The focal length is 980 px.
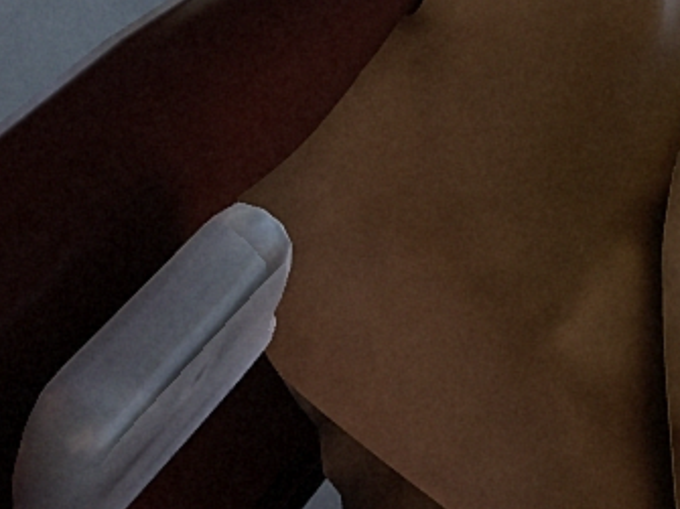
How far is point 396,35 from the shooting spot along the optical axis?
0.237 metres

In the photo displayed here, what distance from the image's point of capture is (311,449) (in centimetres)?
44.3

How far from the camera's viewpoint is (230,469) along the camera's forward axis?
37.1 centimetres

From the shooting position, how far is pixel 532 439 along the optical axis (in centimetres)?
27.0

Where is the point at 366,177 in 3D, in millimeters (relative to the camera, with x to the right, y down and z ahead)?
(7, -20, 254)

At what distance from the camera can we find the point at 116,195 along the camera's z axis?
18.0 centimetres

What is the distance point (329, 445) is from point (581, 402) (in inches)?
2.90

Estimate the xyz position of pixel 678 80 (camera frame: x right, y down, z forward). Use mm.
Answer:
(98, -50, 283)

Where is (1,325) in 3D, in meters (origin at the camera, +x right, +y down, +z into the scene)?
(-0.058, 0.012, 0.168)

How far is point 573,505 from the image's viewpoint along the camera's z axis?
0.267 meters

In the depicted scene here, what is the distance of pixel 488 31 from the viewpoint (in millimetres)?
237

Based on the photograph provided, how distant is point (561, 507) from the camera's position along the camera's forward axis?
0.872ft

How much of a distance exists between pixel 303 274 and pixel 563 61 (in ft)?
0.284

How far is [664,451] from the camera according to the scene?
0.276m
